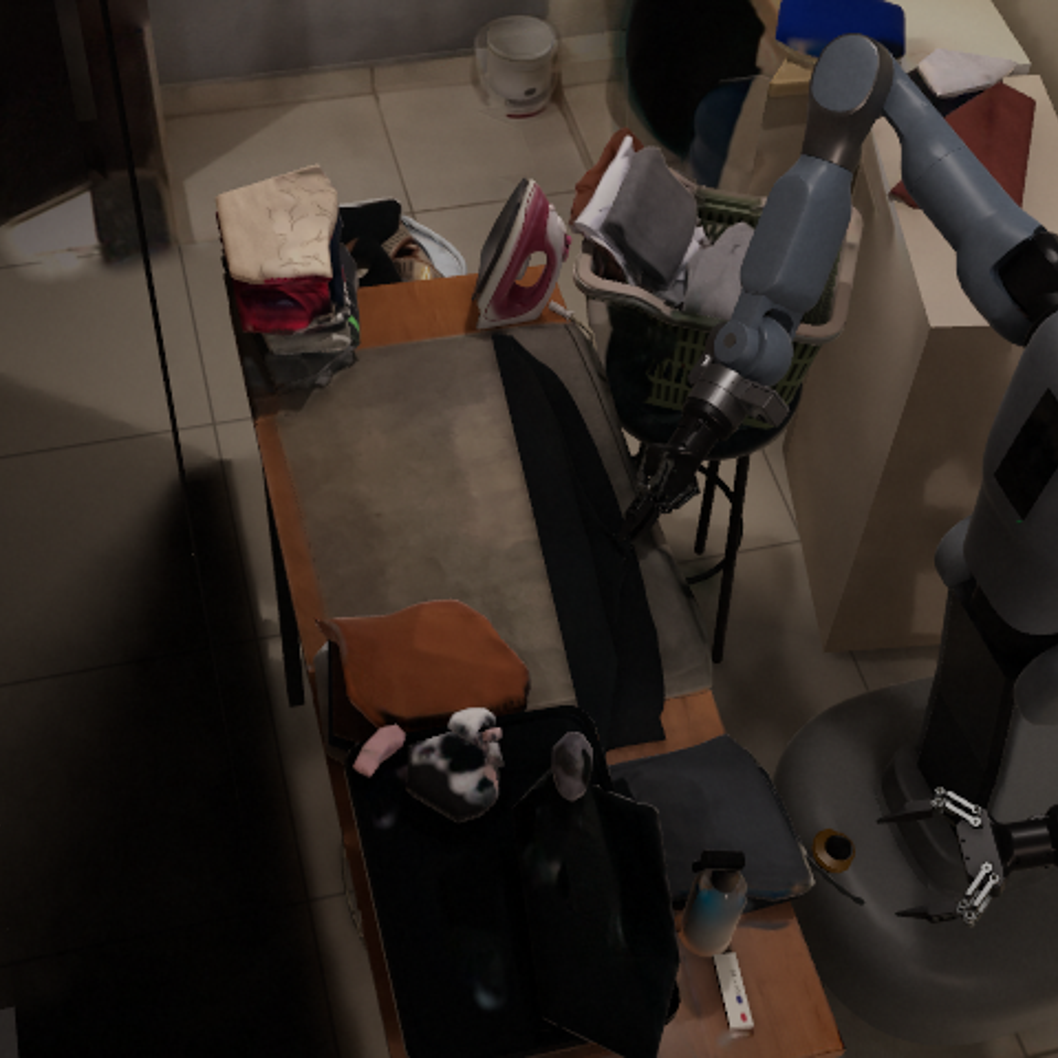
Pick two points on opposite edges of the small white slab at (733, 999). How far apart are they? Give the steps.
True size ~ 8.0 cm
Edge pixels: (723, 954), (741, 1029)
Size in the image = sqrt((741 - 723)**2 + (1029 - 954)**2) = 77 px
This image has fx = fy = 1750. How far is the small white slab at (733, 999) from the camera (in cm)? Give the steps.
Depth = focal length * true size / size in the image = 1750 * 8.0 / 77 = 181.8 cm
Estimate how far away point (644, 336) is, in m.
2.536
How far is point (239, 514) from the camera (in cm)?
334.7
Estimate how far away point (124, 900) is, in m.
2.854
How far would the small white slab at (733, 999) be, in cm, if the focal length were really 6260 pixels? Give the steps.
Depth = focal length * true size / size in the image = 6260 * 8.0 / 77 = 650.4 cm
